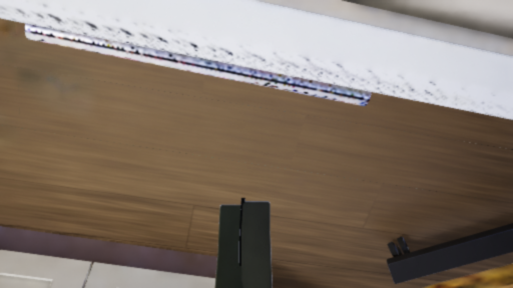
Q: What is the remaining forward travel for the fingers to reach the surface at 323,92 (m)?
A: 0.092 m in the pointing direction.
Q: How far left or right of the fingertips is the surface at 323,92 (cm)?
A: My estimate is 3.2 cm right.
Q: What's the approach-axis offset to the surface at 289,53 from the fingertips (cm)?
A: 3.6 cm in the pointing direction.
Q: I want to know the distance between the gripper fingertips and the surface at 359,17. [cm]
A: My estimate: 6.5 cm.
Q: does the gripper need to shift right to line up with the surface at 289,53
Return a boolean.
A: True
